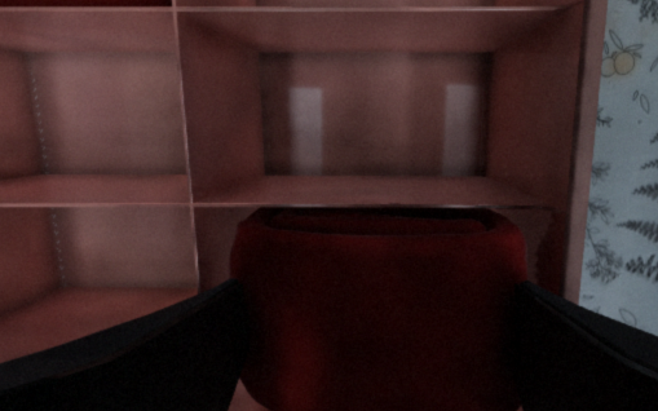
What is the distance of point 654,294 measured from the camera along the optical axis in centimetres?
17.4

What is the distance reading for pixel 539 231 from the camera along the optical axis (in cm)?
11.9

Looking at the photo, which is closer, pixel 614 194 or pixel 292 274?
pixel 292 274

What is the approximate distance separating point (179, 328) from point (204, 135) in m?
0.07

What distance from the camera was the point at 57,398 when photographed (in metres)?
0.06

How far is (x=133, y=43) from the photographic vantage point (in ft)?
0.56

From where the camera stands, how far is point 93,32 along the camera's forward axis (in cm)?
15.5

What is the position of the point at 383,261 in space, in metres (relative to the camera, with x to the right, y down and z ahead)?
(0.015, 0.015, 0.099)

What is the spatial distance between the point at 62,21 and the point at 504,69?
0.16 m

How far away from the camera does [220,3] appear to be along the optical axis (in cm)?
14.6

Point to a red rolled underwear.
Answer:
(400, 327)

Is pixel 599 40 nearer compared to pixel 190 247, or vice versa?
pixel 599 40

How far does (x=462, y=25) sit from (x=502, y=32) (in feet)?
0.07

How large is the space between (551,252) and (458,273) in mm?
40

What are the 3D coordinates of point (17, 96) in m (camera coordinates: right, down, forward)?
(-0.140, -0.051, 0.201)

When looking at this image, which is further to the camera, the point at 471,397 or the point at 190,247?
the point at 190,247

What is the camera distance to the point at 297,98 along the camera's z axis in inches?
7.26

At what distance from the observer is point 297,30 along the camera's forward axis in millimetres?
137
